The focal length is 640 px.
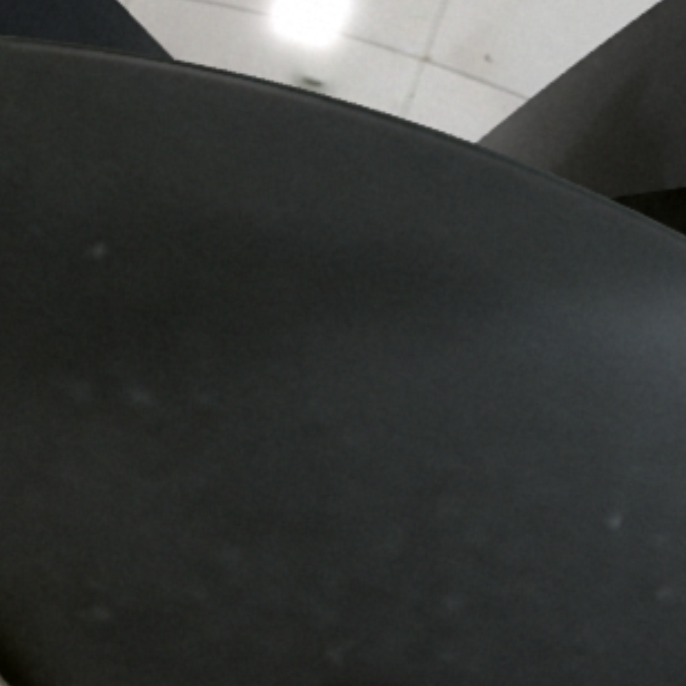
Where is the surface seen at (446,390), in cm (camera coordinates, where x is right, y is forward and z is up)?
(1.9, 11.4, -0.8)

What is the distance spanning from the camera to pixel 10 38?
105 millimetres

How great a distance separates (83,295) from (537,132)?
51.3 centimetres

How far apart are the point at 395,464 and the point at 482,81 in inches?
36.84

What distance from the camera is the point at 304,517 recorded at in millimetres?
118

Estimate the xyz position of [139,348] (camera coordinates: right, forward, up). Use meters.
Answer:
(-0.037, 0.113, 0.000)

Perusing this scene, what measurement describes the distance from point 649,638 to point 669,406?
0.178 feet

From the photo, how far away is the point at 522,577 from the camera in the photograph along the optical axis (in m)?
0.119

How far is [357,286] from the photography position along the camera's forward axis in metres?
0.112

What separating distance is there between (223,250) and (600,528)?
9.0 cm

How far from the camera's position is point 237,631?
12.1cm

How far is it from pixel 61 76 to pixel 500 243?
3.37 inches

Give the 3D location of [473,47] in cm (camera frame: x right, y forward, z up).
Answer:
(19.2, 91.6, 46.2)

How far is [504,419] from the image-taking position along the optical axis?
115 mm

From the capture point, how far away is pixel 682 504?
0.117 metres

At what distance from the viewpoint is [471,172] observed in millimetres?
109

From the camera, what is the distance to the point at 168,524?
118mm

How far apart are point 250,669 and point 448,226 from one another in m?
0.098
